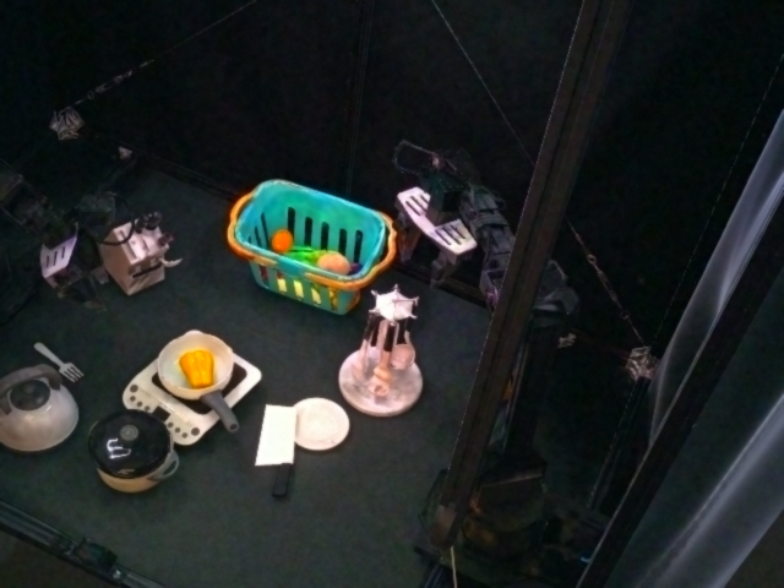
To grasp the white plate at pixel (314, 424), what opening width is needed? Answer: around 0.08 metres
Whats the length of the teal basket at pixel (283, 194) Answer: around 0.28 metres
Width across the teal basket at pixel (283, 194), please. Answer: around 0.19 metres
